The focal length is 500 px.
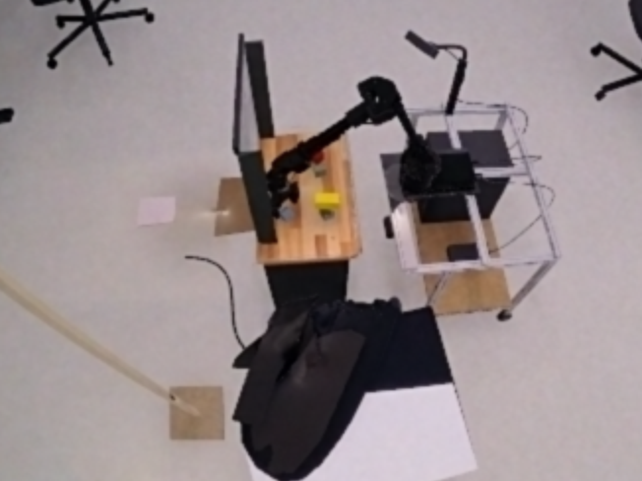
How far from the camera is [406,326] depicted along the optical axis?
1.186 meters

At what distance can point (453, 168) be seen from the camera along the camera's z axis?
125.5 centimetres

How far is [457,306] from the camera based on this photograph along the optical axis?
1541mm

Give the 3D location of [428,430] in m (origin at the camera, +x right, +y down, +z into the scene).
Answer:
(0.240, 0.431, 1.064)

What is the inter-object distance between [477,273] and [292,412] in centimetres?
83.0

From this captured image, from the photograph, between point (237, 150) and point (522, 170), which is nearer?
point (237, 150)

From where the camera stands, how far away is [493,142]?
57.65 inches

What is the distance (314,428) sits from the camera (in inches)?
41.05

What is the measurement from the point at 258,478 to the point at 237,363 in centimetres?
37.8

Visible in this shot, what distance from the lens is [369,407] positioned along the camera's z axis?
1094 mm

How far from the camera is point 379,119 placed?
0.957 meters

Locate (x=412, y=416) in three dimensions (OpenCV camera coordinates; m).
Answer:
(0.205, 0.401, 1.080)

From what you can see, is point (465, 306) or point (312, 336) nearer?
point (312, 336)

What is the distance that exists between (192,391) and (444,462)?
0.887m

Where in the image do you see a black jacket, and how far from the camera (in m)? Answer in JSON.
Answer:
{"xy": [288, 381], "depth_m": 1.084}

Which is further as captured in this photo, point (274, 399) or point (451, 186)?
point (451, 186)

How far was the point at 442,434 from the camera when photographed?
1059mm

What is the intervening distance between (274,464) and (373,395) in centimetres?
27.2
